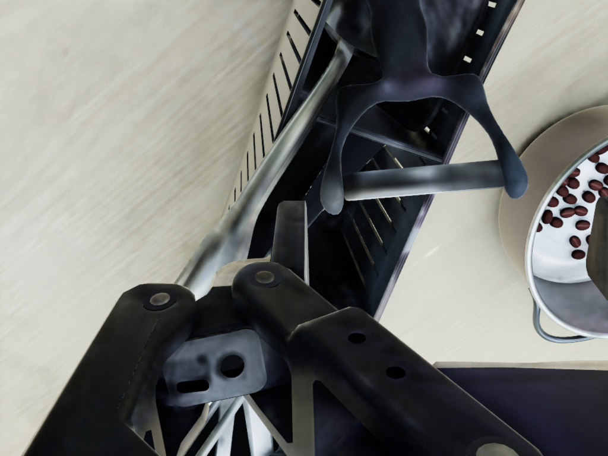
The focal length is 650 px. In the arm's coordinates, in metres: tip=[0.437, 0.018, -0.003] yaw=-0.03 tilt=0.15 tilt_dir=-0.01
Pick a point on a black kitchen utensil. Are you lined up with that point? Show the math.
Black kitchen utensil: pixel (412, 71)
Spot straight below the gripper: (402, 168)
Offset right in the image ≈ 0.009 m
Offset up in the image ≈ 0.025 m
Image right, in the arm's axes = (cos(yaw), sin(yaw)) = (cos(-0.03), sin(-0.03)) = (1.000, -0.030)
Image up, in the arm's axes = (-sin(yaw), cos(yaw)) = (0.030, 1.000)
Move = offset right × image right + offset up × image up = 0.009 × (1.000, -0.030) + 0.025 × (0.030, 1.000) = (0.010, 0.025) m
New position = tip + move = (0.437, 0.018) + (0.010, 0.025) = (0.447, 0.043) m
Distance to move = √(0.010² + 0.025²) = 0.027 m
Lined up (within 0.02 m)? 0.027 ≥ 0.02, so no
